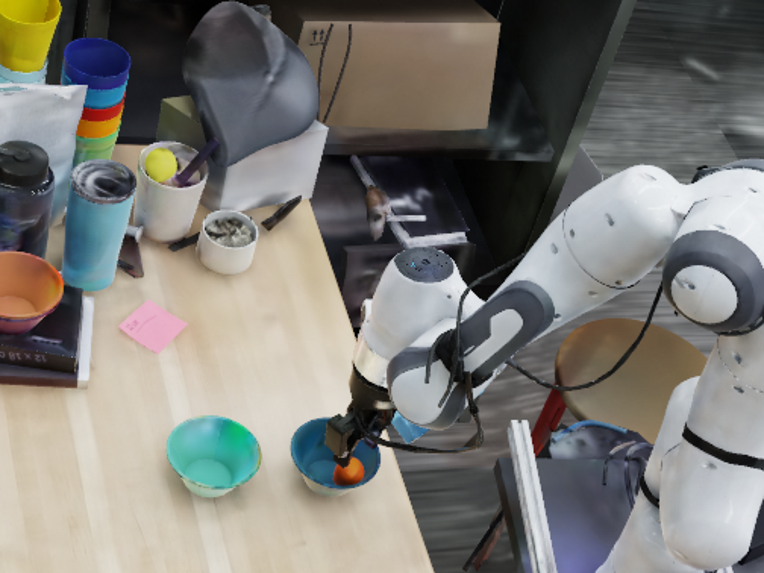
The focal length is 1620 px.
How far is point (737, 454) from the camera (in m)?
1.746
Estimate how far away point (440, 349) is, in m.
1.769
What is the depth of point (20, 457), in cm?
202.5
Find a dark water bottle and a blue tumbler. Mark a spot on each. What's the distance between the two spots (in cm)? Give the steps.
Dark water bottle: pixel (21, 203), depth ≈ 210.3 cm
Blue tumbler: pixel (97, 226), depth ≈ 216.7 cm
Difference in the image plane ≈ 8.4 cm
Depth difference = 216.7 - 210.3 = 6.4 cm
Distance = sqrt(difference in the image plane^2 + depth difference^2) = sqrt(8.4^2 + 6.4^2) = 10.6 cm
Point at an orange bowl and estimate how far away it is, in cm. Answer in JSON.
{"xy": [11, 297], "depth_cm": 213.2}
